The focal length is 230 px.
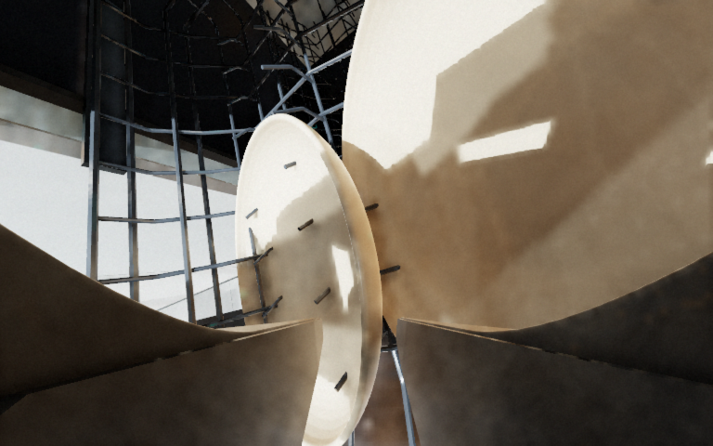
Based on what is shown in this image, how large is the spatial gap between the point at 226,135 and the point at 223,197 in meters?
0.10

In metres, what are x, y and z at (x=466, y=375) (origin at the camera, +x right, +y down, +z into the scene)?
(0.019, 0.026, 0.039)

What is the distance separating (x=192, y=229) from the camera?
0.40m

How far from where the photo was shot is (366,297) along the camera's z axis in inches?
2.98

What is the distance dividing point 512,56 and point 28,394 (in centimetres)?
11.2

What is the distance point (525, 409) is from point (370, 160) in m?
0.15

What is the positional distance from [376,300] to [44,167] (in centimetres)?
31.6

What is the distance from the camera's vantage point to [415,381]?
69mm

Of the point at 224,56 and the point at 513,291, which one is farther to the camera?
the point at 224,56

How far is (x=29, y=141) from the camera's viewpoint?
18.0 centimetres

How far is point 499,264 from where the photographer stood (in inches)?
3.59

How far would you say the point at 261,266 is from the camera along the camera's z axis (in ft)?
0.73

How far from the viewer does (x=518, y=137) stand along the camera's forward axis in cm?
7.7

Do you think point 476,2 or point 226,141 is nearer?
point 476,2

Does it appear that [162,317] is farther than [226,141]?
No

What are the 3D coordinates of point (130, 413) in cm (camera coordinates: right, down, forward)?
(-1.7, 1.5, 1.7)

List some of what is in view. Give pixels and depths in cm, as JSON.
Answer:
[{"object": "dishwasher rack", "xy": [105, 153], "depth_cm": 19.9}]

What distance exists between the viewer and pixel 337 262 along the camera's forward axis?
0.414ft
